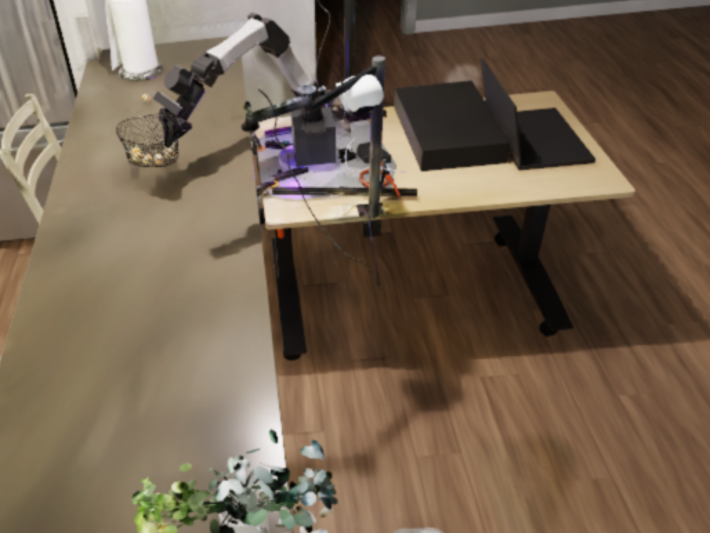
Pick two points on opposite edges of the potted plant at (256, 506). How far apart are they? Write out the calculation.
Real size ≈ 31.7 cm
Edges: (134, 521), (335, 497)
Apparent size = √((335 - 134)² + (521 - 497)²) = 202 px
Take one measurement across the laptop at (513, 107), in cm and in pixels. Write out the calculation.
Real size ≈ 44.4 cm
Edges: (482, 68), (559, 166)
Apparent size = √((559 - 482)² + (166 - 68)²) = 125 px
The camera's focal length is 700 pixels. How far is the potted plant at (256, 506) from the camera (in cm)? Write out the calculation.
Depth = focal length × real size / apparent size = 700 × 31.7 / 202 = 109.9 cm
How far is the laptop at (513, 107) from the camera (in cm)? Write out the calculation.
Depth = focal length × real size / apparent size = 700 × 44.4 / 125 = 248.6 cm
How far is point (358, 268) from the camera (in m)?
3.149
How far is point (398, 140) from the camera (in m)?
2.579
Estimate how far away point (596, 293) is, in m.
2.911
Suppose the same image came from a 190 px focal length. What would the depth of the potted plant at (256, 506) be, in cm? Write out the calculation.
Depth = focal length × real size / apparent size = 190 × 31.7 / 202 = 29.8 cm
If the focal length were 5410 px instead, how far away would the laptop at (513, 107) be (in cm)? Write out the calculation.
Depth = focal length × real size / apparent size = 5410 × 44.4 / 125 = 1921.6 cm
